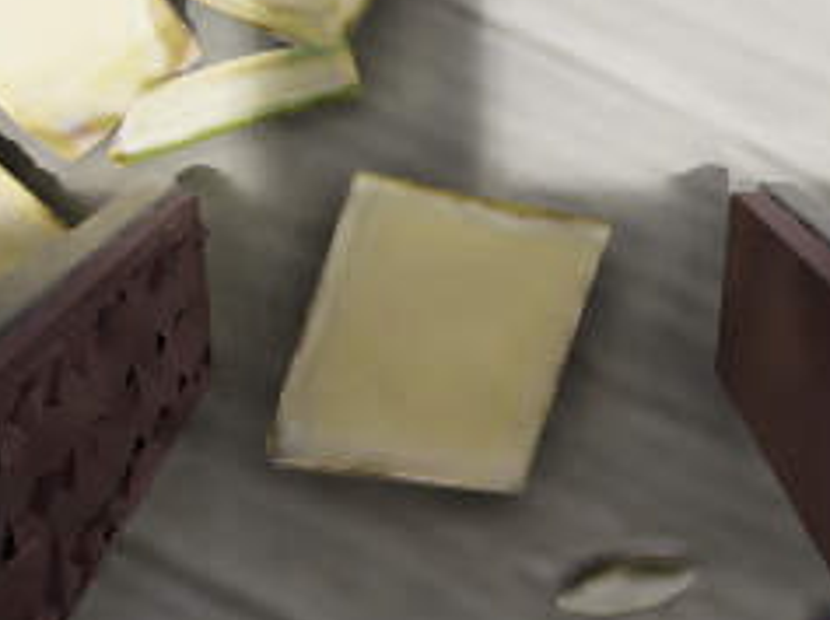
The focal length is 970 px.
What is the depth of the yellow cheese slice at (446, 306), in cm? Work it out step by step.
Physical size ≈ 3.2 cm
Edges: (389, 479), (483, 196)
Apparent size = √((483 − 389)² + (479 − 196)²) = 298 px
Distance = focal length × physical size / apparent size = 970 × 3.2 / 298 = 10.4 cm
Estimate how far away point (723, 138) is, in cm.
11.7
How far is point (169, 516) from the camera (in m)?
0.104
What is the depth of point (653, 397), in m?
0.108
